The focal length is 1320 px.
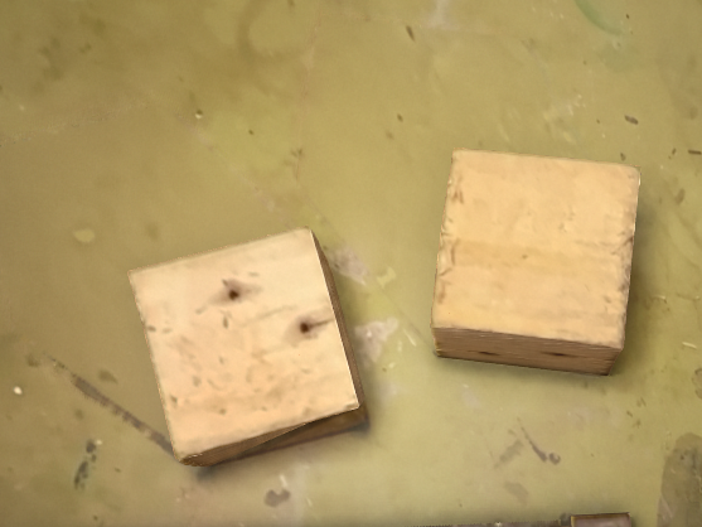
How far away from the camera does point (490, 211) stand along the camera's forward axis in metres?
0.553

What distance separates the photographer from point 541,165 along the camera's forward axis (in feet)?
1.825

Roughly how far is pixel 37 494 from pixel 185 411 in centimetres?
11.7

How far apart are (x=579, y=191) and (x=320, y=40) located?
0.176 meters

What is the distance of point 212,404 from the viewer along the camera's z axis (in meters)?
0.544

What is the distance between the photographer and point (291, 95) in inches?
25.87

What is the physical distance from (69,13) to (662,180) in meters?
0.309

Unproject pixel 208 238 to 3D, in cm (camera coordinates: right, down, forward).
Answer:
(-6.9, -1.2, 64.2)

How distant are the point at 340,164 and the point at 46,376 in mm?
174

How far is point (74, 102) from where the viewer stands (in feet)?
2.179

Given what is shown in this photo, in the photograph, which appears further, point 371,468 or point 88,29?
point 88,29

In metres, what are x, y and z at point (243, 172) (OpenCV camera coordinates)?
(-0.052, -0.045, 0.649)

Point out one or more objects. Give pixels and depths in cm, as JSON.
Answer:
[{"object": "light wooden block", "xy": [266, 367], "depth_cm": 54.6}]

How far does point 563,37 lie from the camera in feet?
2.149

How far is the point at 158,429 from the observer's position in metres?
0.620

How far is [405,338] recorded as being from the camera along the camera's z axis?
623 mm

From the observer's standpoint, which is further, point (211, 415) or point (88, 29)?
point (88, 29)

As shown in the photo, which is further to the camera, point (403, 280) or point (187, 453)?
point (403, 280)
